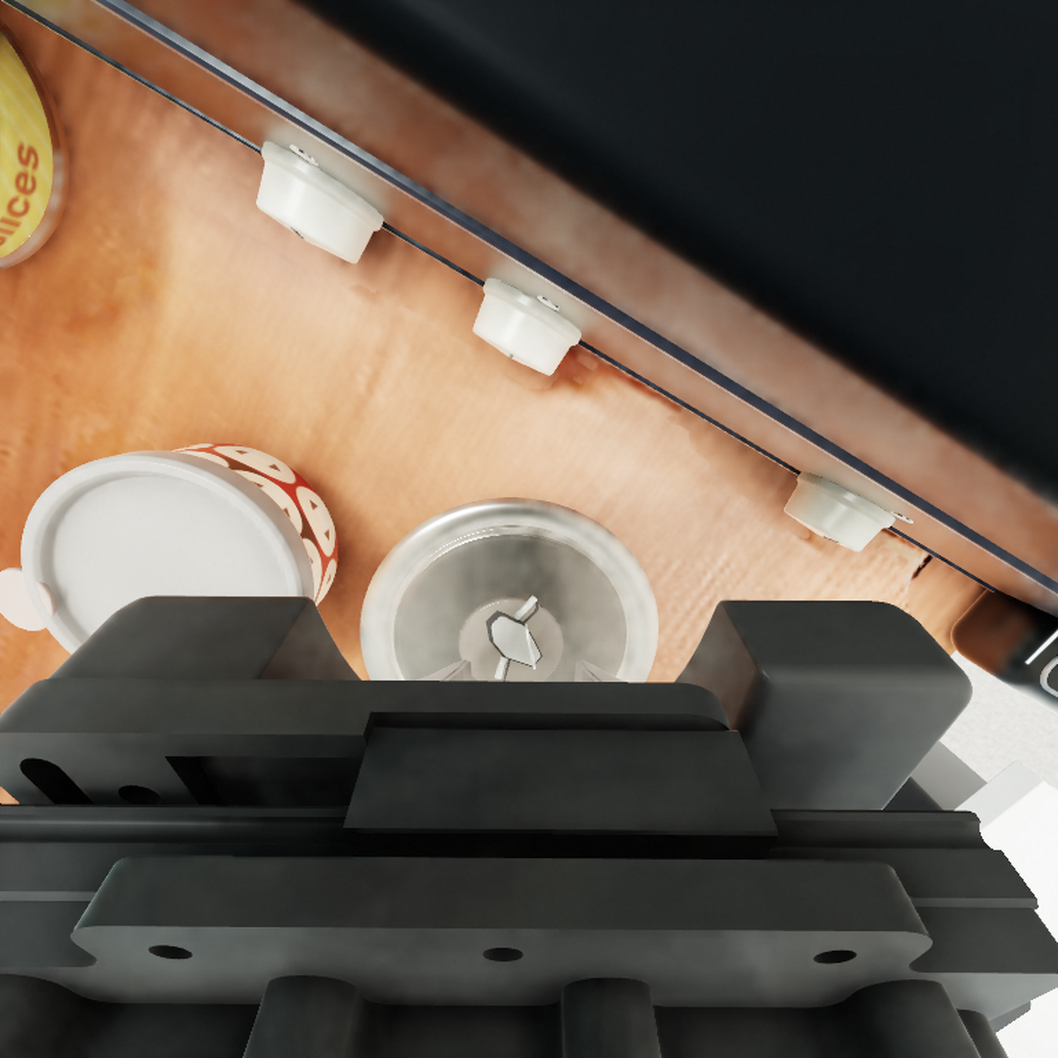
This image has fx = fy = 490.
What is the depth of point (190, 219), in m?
0.127
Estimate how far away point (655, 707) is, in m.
0.039
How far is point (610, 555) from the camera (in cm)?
15.9
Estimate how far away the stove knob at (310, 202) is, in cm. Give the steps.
Real span ≈ 1.4 cm
Edge pixels: (291, 231), (329, 175)
Span in pixels = √((329 − 291)² + (231 − 175)²) = 68 px
Depth = focal length × real span ÷ span in pixels = 490 × 1.4 ÷ 68 = 10.1 cm
